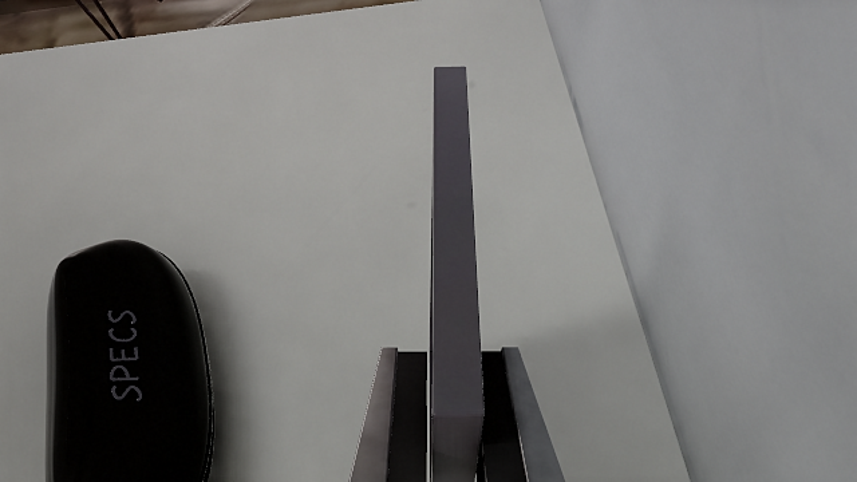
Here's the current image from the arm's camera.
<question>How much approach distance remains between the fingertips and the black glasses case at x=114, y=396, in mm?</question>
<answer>92 millimeters</answer>
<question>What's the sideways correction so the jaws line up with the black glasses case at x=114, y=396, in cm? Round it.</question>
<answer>left 14 centimeters</answer>
